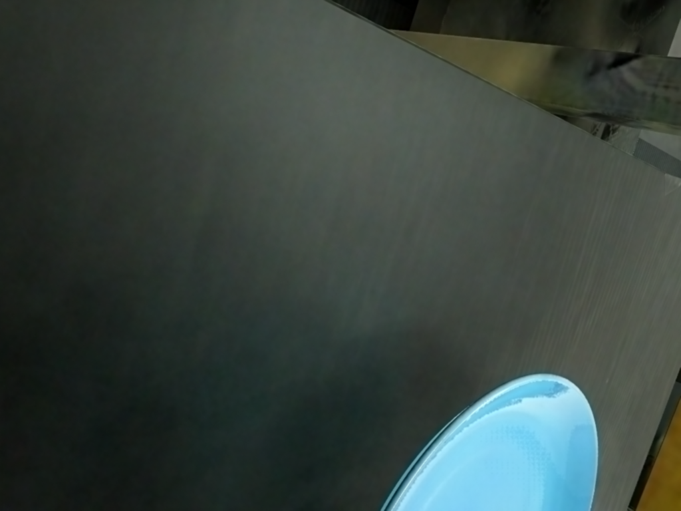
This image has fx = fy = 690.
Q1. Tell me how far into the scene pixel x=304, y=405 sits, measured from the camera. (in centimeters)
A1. 18.8

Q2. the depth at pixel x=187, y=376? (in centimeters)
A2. 15.8

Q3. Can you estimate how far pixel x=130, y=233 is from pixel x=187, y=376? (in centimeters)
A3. 3.9

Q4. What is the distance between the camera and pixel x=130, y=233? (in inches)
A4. 5.4

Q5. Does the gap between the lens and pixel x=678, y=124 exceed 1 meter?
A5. no

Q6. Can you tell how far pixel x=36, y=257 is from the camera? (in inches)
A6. 5.0

